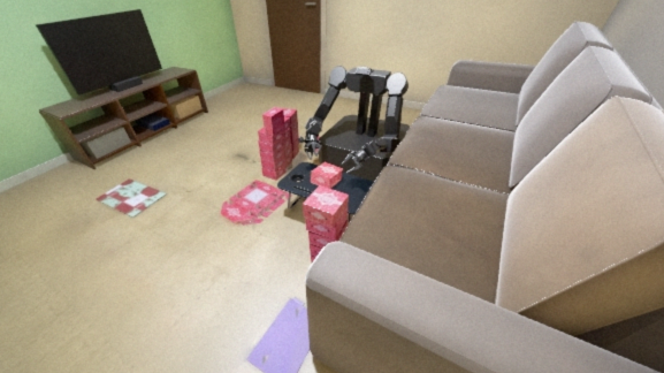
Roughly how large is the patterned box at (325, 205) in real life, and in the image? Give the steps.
Real size ~ 16.4 cm
Edge pixels: (307, 198), (343, 213)
Size in pixels = sqrt((343 - 307)**2 + (213 - 198)**2) = 39 px
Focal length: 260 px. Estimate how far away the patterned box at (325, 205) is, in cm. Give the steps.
Depth = focal length * real size / size in pixels = 260 * 16.4 / 39 = 109.3 cm
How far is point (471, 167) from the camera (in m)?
1.302
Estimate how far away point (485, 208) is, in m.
1.085
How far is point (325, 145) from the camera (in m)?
2.033
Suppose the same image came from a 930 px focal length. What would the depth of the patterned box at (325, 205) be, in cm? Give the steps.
Depth = focal length * real size / size in pixels = 930 * 16.4 / 39 = 391.1 cm
